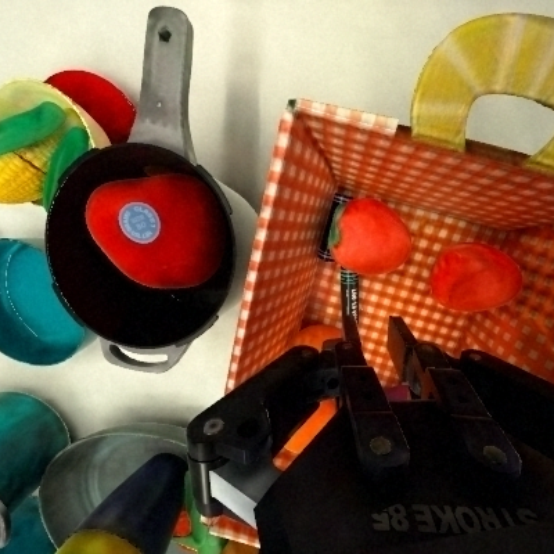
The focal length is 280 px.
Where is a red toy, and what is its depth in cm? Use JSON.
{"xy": [151, 222], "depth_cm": 16.1}
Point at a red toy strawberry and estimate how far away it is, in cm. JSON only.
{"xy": [373, 225], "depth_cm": 16.6}
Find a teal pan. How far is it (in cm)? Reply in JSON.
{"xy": [10, 281], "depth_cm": 26.2}
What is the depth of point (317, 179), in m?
0.160
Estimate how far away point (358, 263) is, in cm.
17.3
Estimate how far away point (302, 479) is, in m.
0.065
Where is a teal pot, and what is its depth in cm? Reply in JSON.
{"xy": [3, 466], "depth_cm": 24.4}
